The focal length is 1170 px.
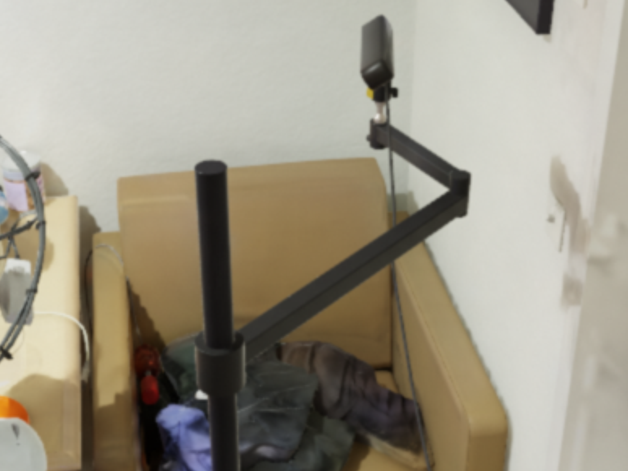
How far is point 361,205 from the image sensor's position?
2.508 meters

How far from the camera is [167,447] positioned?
2.134 m

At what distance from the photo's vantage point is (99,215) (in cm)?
265.9

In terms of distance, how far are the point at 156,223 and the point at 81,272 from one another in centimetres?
37.6

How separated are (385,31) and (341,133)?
45.97 inches

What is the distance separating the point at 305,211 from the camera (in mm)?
2488

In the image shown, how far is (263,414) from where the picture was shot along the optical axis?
87.17 inches

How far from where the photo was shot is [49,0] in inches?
93.99

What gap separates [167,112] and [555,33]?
1.088 m

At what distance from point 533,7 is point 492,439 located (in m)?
0.769

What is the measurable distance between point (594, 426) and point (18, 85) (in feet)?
4.572

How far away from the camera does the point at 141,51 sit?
2.479 metres

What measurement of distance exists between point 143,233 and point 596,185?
3.740ft

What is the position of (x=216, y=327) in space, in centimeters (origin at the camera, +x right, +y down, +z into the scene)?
(-9.2, 8.6, 109.5)

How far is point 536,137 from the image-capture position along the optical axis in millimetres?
1823

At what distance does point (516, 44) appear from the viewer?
1882 mm

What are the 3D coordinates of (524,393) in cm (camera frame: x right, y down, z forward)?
(35.4, 26.6, 198.3)

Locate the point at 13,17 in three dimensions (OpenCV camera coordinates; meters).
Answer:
(-0.618, -0.449, 2.391)
